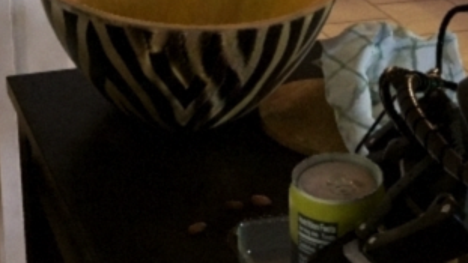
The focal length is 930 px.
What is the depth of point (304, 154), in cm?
94.5
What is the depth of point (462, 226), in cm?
47.5
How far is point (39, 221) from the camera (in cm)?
114.0
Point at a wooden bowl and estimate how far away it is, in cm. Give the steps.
Location: (212, 30)
Edge pixels: (53, 30), (321, 30)
Apparent size = 321 - 53 = 268 px
Real size ≈ 26.0 cm
Depth = focal length · real size / apparent size = 930 · 26.0 / 268 = 90.2 cm
